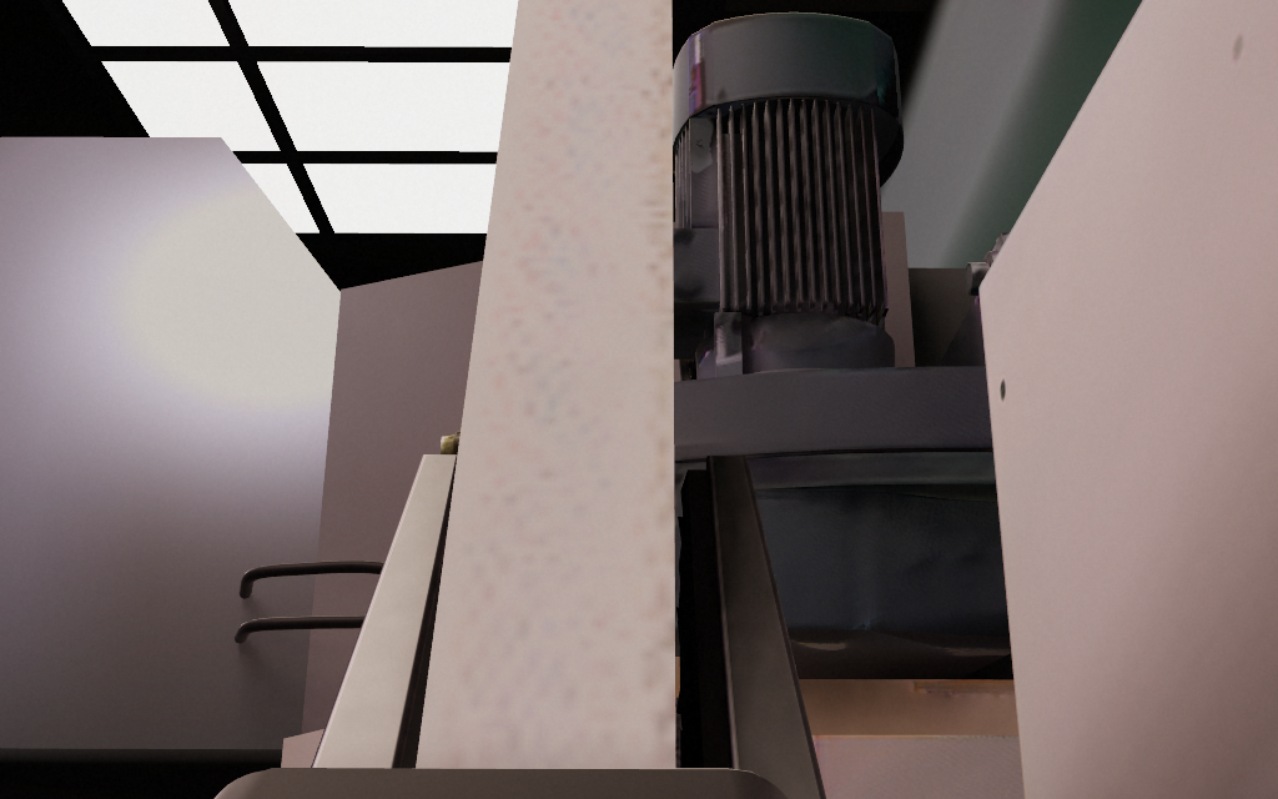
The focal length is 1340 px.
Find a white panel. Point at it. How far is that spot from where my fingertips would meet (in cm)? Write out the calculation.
Where the fingertips would meet: pixel (586, 559), depth ≈ 14.0 cm
White panel: pixel (541, 514), depth ≈ 10.5 cm
Ahead = object depth - fingertip depth = 10.5 - 14.0 = -3.5 cm
Right of the fingertips ≈ -0.2 cm
Down from the fingertips ≈ -0.8 cm
Distance = √(ahead² + right² + down²) = √((-3.5)² + (-0.2)² + (-0.8)²) = 3.6 cm
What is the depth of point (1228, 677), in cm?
37.1
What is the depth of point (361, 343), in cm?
169.5
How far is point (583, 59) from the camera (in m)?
0.146
